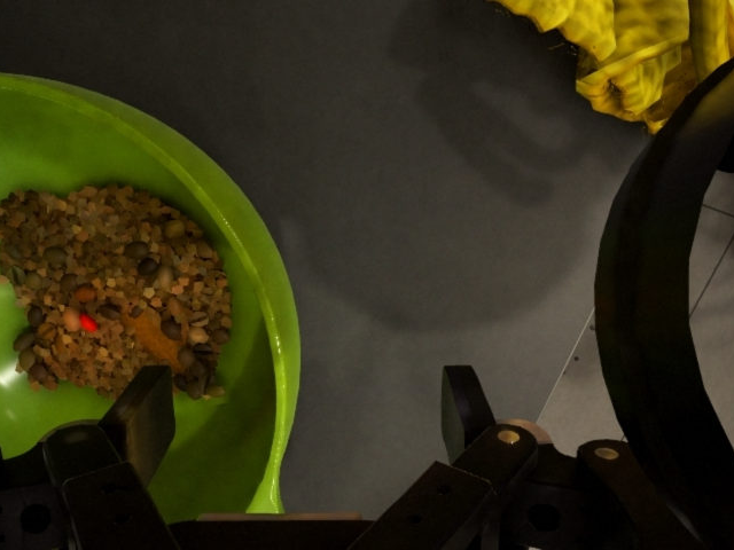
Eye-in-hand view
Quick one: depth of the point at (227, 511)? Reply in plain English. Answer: From where the picture was taken, the point at (227, 511) is about 9.7 inches away.
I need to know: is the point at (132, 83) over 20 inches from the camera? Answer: No.
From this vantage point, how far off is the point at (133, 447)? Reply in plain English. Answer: Along the camera's viewing axis, the point at (133, 447) is 5.8 inches out.
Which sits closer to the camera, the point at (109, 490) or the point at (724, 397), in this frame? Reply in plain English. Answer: Of the two, the point at (109, 490) and the point at (724, 397), the one nearest the camera is the point at (109, 490).
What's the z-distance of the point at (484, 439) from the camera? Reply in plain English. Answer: From the viewpoint of this photo, the point at (484, 439) is 5.2 inches away.
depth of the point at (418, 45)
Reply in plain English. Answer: The camera sees the point at (418, 45) at a depth of 10.1 inches.
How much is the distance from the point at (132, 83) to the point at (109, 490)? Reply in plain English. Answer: A string stretched from the point at (132, 83) to the point at (109, 490) would measure 8.3 inches.
